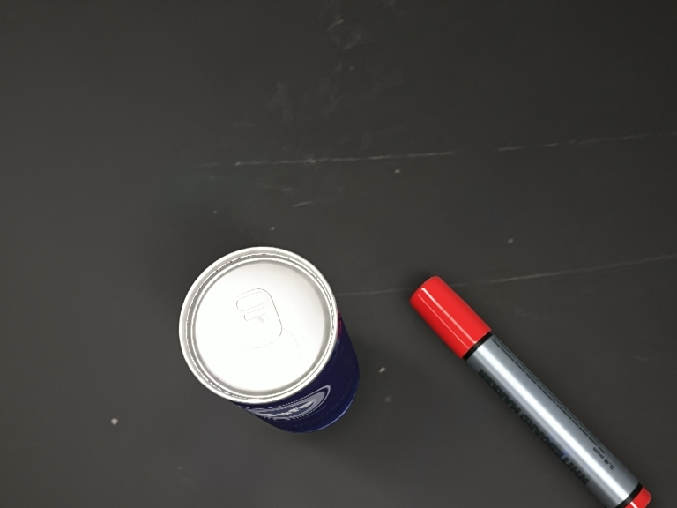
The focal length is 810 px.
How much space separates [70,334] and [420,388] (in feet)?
0.53

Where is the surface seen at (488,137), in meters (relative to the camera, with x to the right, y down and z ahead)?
(0.072, -0.056, 0.385)

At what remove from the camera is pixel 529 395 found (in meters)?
0.33

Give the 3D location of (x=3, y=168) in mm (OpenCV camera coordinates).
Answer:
(-163, -42, 403)

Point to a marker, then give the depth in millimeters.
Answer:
(584, 466), 320 millimeters

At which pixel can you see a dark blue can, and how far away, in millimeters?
(307, 363), 255 millimeters

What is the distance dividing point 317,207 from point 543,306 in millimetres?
113

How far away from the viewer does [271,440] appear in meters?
0.35

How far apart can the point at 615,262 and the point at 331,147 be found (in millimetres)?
143

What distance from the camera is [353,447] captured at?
347 mm

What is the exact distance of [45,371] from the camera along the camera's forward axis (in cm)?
37.0

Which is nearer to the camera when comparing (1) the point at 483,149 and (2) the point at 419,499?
(2) the point at 419,499

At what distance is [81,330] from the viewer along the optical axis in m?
0.37

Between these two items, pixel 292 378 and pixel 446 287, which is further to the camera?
pixel 446 287

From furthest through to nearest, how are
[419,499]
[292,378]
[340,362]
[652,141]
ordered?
[652,141] → [419,499] → [340,362] → [292,378]

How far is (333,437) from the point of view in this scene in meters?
0.35

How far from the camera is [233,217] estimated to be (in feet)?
1.26

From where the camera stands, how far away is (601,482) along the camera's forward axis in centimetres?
31.7

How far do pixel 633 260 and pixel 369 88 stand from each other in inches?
5.89
